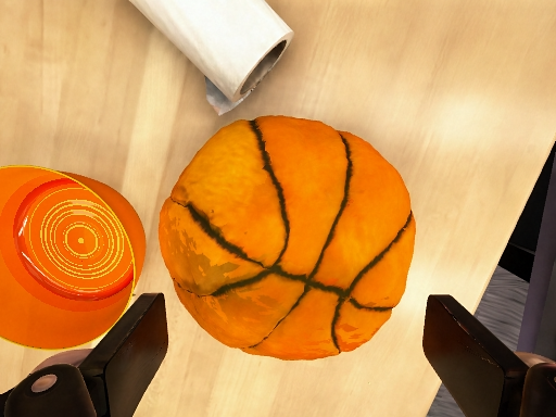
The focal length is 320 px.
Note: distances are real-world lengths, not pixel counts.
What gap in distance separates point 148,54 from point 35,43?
0.075m

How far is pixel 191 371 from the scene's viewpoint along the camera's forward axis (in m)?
0.269

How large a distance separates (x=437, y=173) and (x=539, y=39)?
0.105 metres

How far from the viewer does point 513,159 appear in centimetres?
23.0

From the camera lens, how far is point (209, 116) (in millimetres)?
225

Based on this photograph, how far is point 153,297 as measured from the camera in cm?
10.1

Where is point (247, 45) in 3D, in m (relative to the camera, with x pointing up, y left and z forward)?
(0.083, 0.016, 0.165)

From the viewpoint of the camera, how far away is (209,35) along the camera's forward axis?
0.547 ft

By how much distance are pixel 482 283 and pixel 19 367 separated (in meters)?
0.381

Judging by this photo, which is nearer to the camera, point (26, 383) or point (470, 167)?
point (26, 383)

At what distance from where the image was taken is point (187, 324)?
260 mm

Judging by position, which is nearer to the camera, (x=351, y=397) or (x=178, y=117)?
(x=178, y=117)

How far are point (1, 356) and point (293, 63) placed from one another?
0.328m

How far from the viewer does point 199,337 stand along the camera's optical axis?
262mm

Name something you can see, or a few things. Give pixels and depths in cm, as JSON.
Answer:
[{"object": "orange ball", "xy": [321, 273], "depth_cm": 13.9}]

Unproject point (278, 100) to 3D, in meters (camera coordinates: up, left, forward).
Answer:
(0.074, 0.000, 0.223)

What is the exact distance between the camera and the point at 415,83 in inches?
8.65

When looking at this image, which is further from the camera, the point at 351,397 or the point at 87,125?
the point at 351,397
